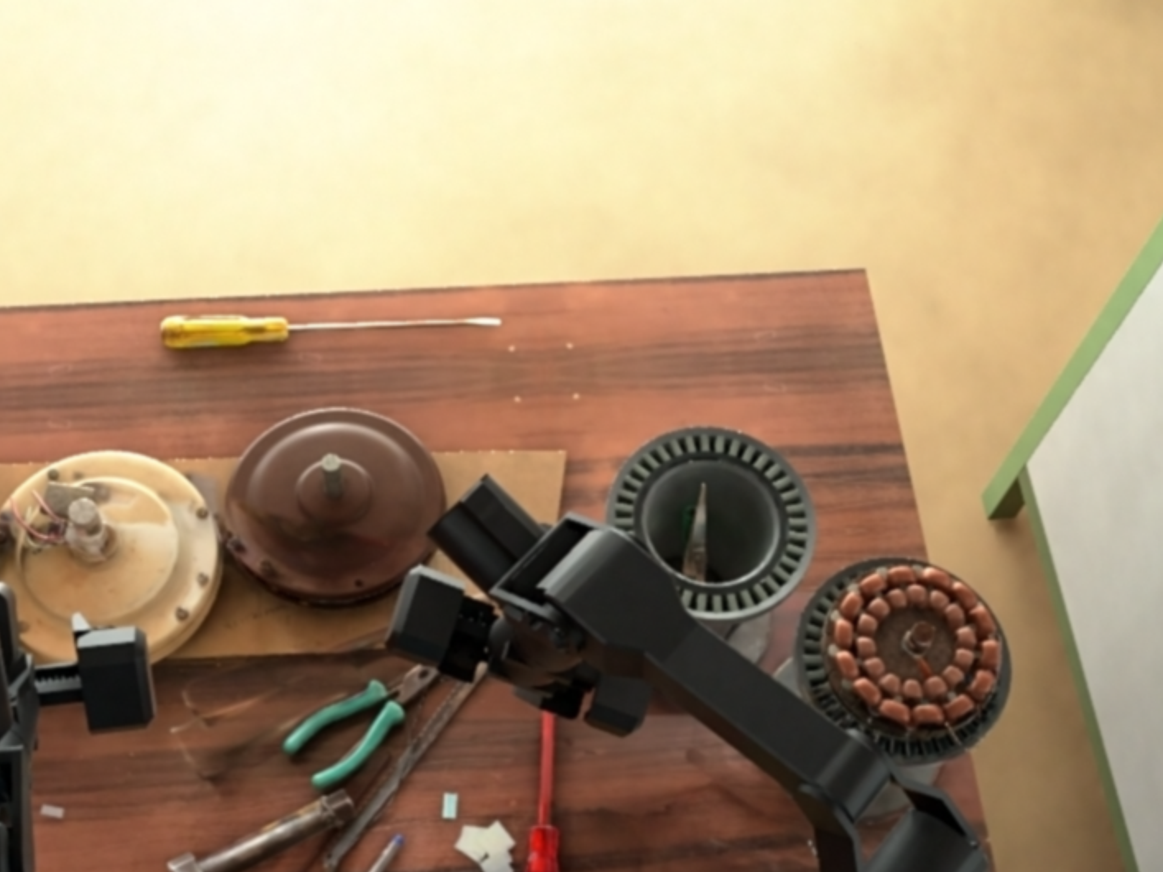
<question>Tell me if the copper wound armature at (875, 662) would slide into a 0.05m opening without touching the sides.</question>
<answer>no</answer>
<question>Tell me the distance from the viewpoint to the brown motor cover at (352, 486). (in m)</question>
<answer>1.44m</answer>
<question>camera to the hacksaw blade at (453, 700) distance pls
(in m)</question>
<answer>1.42m</answer>
